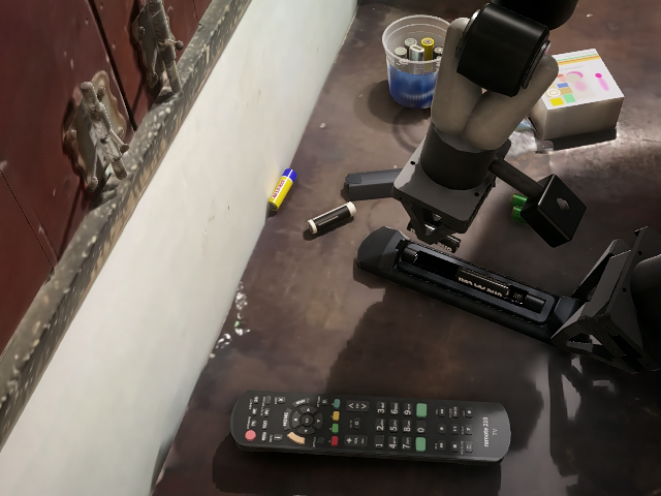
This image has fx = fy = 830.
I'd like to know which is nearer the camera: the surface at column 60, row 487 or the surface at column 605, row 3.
The surface at column 60, row 487.
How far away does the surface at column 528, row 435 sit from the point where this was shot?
67.7 cm.
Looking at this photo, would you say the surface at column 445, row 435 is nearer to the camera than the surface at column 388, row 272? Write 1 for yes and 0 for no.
1
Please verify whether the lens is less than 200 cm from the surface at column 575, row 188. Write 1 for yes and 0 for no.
1
